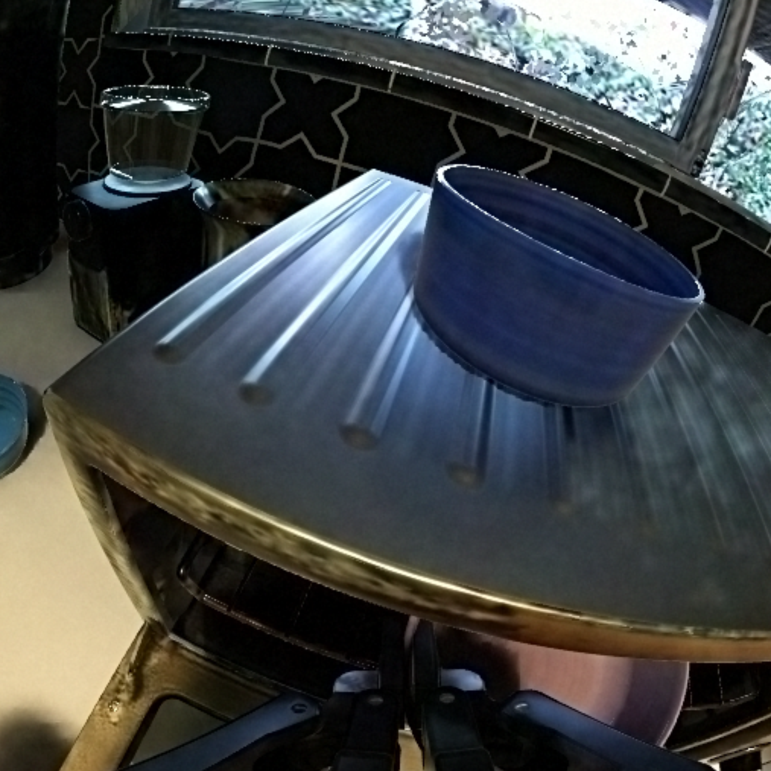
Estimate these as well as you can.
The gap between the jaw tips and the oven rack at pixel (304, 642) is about 4.7cm.
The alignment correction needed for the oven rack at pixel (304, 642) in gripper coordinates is 4.1cm left and 1.7cm down.
